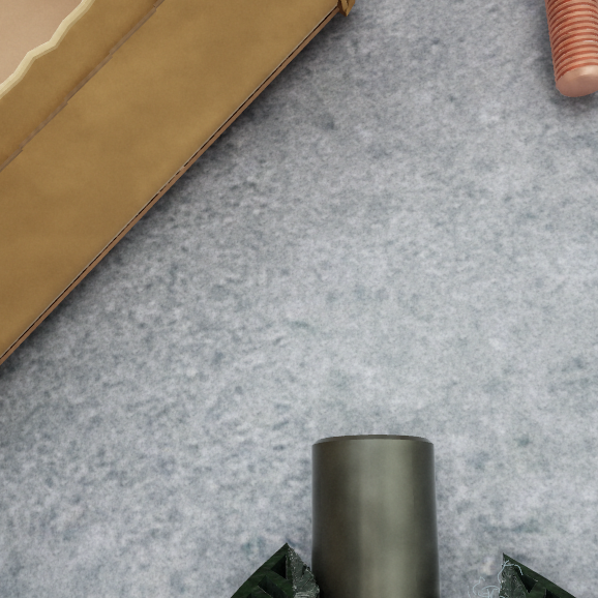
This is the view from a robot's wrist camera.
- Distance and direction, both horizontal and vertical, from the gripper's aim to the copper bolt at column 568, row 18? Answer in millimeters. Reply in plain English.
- The sideways and vertical offset from the gripper's axis to the copper bolt at column 568, row 18 is 46 mm to the right and 89 mm up.
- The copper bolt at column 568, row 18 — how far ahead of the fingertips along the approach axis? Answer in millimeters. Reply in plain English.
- To be level with the copper bolt at column 568, row 18, the gripper must still advance 51 mm.
